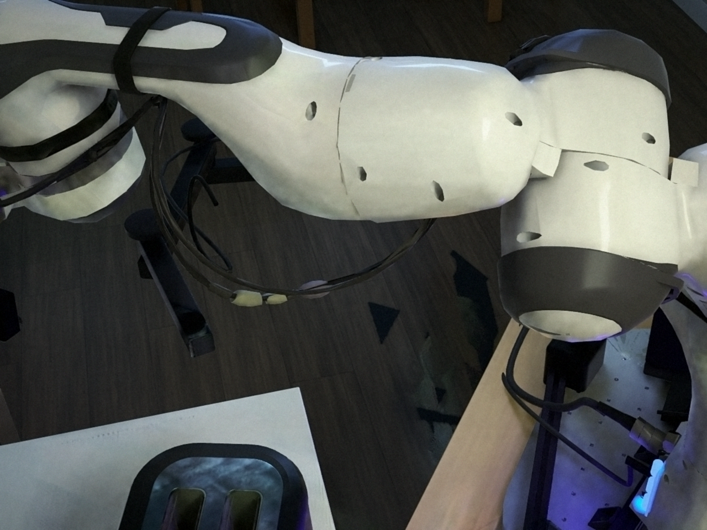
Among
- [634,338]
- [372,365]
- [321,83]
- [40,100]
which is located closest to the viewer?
[321,83]

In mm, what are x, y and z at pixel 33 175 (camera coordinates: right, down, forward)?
(-239, -67, 784)

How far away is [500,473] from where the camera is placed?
1.294 meters

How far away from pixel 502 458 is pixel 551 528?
0.439 ft

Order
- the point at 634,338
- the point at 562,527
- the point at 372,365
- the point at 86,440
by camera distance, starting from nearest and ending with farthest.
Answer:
1. the point at 86,440
2. the point at 562,527
3. the point at 634,338
4. the point at 372,365

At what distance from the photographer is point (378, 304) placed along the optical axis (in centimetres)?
264.4

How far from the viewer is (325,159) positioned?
2.190 ft

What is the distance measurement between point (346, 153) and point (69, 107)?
0.225 metres

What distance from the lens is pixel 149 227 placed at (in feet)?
3.152

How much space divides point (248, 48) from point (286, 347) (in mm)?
1899

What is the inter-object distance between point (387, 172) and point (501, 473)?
73.1 cm

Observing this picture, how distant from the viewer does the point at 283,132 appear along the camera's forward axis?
2.208 feet

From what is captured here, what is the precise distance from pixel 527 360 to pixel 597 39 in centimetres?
78.8

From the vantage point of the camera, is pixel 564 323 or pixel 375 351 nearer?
pixel 564 323

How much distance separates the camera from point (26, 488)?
1.097 metres

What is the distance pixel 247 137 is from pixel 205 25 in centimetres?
8.3

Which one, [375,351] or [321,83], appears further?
[375,351]

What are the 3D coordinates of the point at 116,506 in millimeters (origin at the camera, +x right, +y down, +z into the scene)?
(-243, 247, 1073)

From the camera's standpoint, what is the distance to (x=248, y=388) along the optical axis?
2.443 metres

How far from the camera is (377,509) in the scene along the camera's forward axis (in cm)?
216.6

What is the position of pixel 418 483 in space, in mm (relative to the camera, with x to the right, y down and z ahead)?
(138, 461, 2210)

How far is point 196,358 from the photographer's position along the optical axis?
252.9 centimetres
